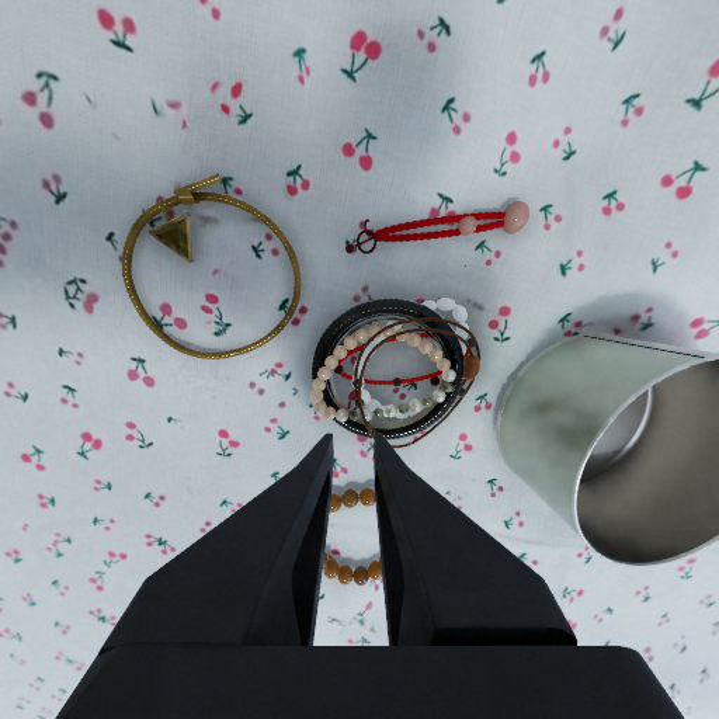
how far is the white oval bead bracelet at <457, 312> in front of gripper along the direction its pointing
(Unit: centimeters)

4.1 centimeters.

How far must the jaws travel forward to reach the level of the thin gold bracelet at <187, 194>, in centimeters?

3.3 centimeters.

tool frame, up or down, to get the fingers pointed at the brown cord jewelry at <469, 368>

Up.

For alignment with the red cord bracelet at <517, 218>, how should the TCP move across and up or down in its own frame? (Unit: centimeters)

Right 7.3 centimeters, up 9.1 centimeters.

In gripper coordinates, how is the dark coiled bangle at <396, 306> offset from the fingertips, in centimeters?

Right 2.0 centimeters, up 5.3 centimeters, forward 3.2 centimeters.

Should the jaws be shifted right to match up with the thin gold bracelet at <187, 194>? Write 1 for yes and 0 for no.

0

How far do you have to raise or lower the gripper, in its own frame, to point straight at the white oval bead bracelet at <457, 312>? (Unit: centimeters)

Up 4.9 centimeters.

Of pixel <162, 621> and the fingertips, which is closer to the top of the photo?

The fingertips.

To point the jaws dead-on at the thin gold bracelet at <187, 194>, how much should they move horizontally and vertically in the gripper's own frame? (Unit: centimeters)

Left 6.7 centimeters, up 9.9 centimeters.

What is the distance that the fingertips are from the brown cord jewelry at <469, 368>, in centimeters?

7.5 centimeters.

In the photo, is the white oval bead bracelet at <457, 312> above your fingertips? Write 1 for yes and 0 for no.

1.

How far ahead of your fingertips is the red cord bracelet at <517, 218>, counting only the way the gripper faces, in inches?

1.7 inches.

